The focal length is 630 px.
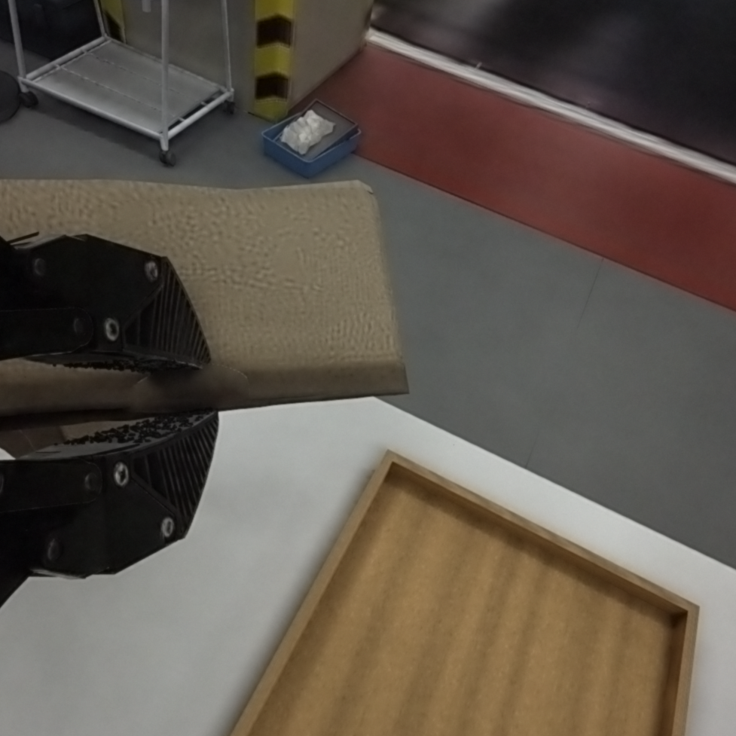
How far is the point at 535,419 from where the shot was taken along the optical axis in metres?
1.597

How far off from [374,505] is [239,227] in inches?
12.37

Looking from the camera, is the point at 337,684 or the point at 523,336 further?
the point at 523,336

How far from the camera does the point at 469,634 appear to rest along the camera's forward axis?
44.5cm

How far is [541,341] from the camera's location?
177.2 cm

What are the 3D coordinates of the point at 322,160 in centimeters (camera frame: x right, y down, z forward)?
(-14.9, -68.6, 207.0)

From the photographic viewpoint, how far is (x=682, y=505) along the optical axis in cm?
150.4

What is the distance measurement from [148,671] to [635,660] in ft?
1.106

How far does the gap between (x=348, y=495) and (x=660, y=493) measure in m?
1.260

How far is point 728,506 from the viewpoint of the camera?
1.524 metres

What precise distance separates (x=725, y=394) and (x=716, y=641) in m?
1.483

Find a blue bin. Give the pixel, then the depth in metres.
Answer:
(285, 158), 2.062 metres

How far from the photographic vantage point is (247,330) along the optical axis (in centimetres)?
21.9

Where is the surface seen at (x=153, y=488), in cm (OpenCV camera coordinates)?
(-5.3, 3.0, 15.6)

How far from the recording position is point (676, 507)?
149.9 centimetres

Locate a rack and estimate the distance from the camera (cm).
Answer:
[164, 92], 183.1 cm

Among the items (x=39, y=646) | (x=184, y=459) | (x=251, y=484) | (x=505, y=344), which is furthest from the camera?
(x=505, y=344)

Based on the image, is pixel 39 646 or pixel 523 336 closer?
pixel 39 646

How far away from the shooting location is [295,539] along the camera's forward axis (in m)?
0.475

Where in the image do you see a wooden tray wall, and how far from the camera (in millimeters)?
[676,674], 439 millimeters
